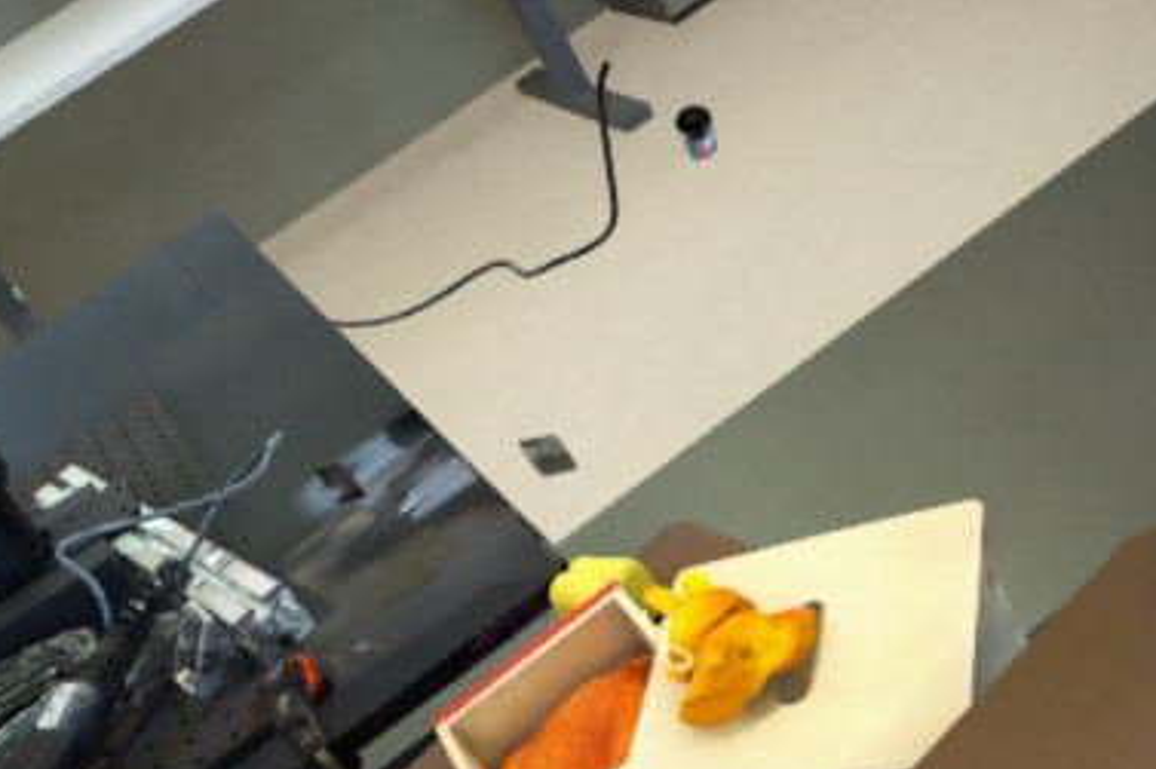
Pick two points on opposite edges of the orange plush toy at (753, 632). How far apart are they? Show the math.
Real size ≈ 6.7 cm
Edge pixels: (663, 661), (815, 613)
Apparent size = √((815 − 663)² + (661 − 613)²) = 159 px
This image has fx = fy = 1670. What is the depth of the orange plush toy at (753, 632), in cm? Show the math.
Distance = focal length × real size ÷ apparent size = 1670 × 6.7 ÷ 159 = 70.4 cm
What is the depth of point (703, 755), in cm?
67.5
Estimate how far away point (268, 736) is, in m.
0.998
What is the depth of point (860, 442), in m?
2.284
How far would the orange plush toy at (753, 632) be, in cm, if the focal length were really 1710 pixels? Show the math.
Distance = focal length × real size ÷ apparent size = 1710 × 6.7 ÷ 159 = 72.1 cm
